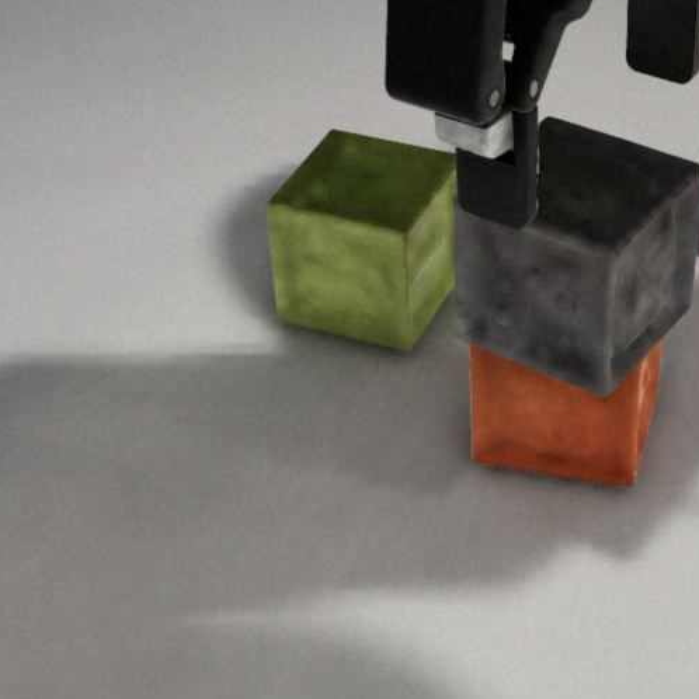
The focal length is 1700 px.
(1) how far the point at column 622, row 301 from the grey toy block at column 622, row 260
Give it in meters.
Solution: 0.015m
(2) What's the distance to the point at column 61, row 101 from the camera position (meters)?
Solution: 0.766m
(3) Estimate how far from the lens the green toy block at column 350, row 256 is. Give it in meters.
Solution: 0.600m
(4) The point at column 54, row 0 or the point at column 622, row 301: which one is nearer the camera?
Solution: The point at column 622, row 301
